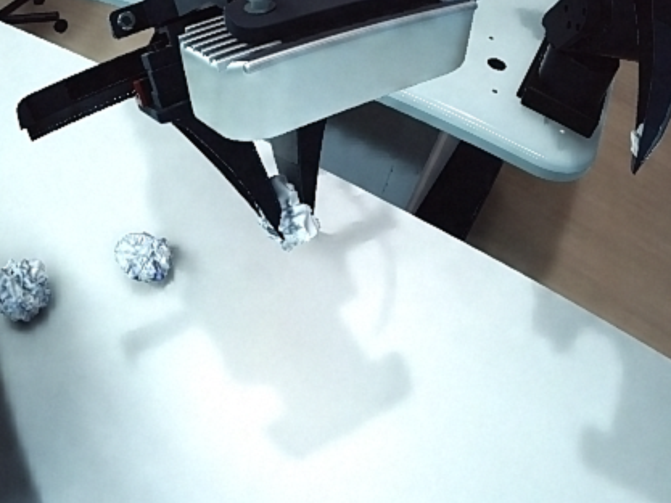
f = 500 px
(1) Now determine: the surface at x=464, y=219 or the surface at x=567, y=412, which is farther from the camera? Reply in plain English.
Solution: Of the surface at x=464, y=219 and the surface at x=567, y=412, the one farther from the camera is the surface at x=464, y=219.
(2) The surface at x=139, y=302 vs the surface at x=296, y=463: is the first one farther from the camera?
Solution: Yes.
(3) Find the depth of the surface at x=417, y=172. Reply in plain English.
Solution: Seen from the camera, the surface at x=417, y=172 lies at a depth of 26.4 in.
(4) Camera-to-surface at x=208, y=58 range? Reply in plain English.
Solution: The z-distance from the camera to the surface at x=208, y=58 is 3.6 in.
(5) Checking: how far is the surface at x=111, y=405 from my camera right now? Reply in plain English.
Solution: Judging by eye, the surface at x=111, y=405 is 9.6 in from the camera.
(6) Could you work out the distance between the surface at x=111, y=405 and the surface at x=567, y=412? Reply in plain English.
Solution: The 3D distance between the surface at x=111, y=405 and the surface at x=567, y=412 comes to 10.1 in.
